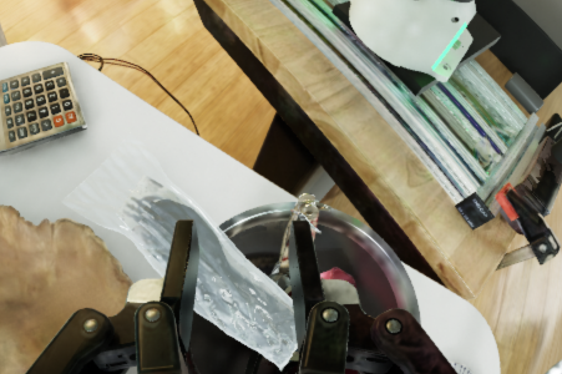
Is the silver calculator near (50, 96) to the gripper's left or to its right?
Left.
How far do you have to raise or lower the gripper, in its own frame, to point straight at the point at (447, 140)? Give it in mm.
105 millimeters down.
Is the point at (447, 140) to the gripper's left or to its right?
Right.
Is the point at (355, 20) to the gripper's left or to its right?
Right.
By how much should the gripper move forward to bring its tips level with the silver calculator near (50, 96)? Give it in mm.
~236 millimeters.
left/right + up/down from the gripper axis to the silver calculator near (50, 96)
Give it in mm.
215 millimeters to the left; 51 millimeters down.
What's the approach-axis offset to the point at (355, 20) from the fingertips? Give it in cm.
~35 centimeters.
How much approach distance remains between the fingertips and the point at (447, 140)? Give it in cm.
~23 centimeters.
